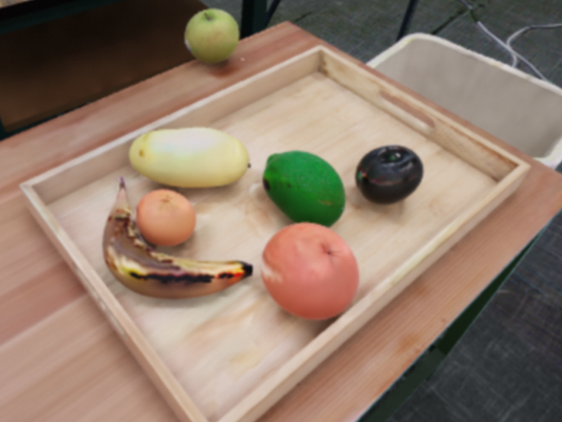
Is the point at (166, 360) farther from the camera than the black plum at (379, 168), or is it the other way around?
the black plum at (379, 168)
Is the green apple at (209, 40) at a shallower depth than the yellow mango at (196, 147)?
no
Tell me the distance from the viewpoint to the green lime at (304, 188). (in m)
0.443 m
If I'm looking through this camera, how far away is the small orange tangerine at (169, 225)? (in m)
0.422 m
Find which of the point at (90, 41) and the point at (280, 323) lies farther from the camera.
the point at (90, 41)
